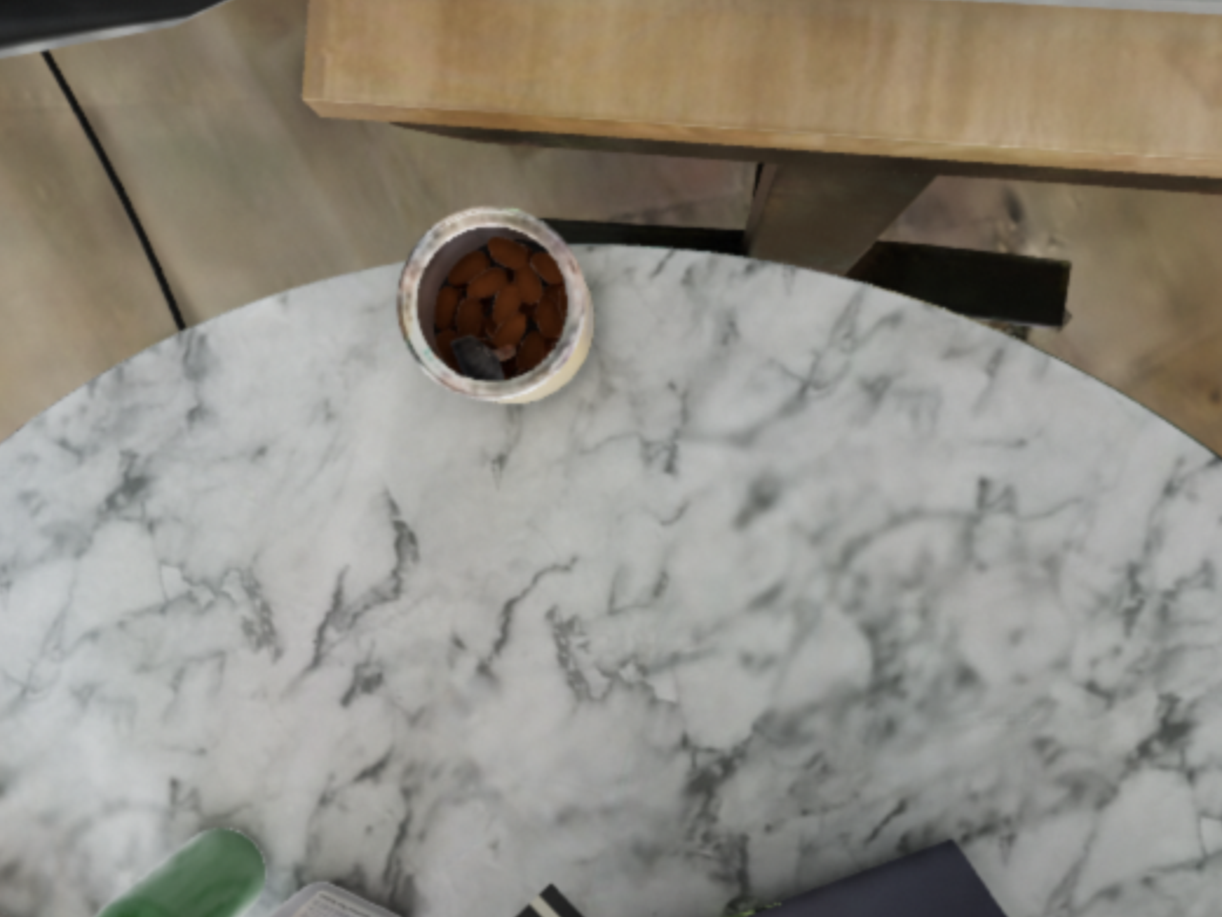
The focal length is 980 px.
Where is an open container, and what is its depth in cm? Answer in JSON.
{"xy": [535, 313], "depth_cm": 48.8}
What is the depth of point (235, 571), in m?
0.523
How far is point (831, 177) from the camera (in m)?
0.629
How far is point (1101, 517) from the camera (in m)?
0.475
